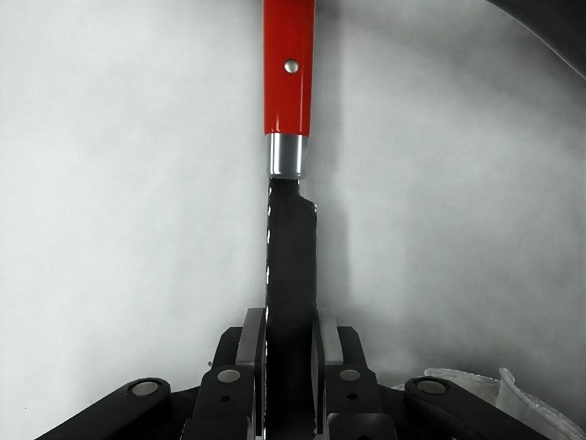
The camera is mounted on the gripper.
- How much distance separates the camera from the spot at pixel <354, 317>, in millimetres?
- About 179 millimetres from the camera.
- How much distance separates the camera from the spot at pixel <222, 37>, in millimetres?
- About 178 millimetres from the camera.
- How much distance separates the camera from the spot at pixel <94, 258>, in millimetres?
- About 177 millimetres from the camera.
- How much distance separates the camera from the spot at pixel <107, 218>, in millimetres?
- About 177 millimetres from the camera.
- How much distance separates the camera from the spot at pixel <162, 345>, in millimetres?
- About 177 millimetres from the camera.
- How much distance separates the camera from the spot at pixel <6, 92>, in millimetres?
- About 176 millimetres from the camera.
